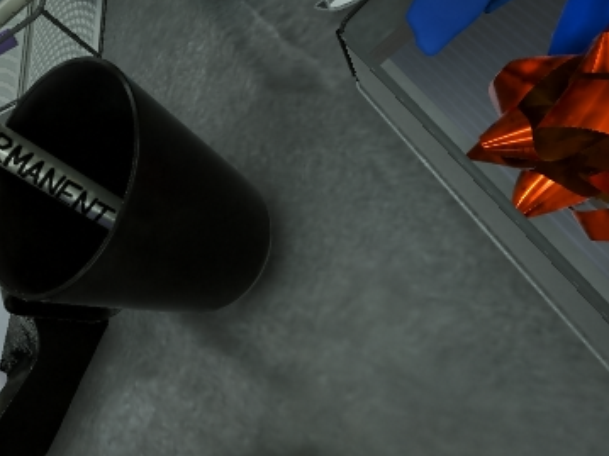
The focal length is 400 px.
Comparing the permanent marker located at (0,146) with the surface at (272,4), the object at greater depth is the surface at (272,4).
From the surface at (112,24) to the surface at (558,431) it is 349 millimetres.
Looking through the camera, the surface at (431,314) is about 170 millimetres away.
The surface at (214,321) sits 198 millimetres from the camera.
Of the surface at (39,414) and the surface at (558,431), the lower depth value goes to the surface at (558,431).
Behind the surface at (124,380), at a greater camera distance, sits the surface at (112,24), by 90 millimetres.
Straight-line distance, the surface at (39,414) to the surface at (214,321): 129 millimetres.
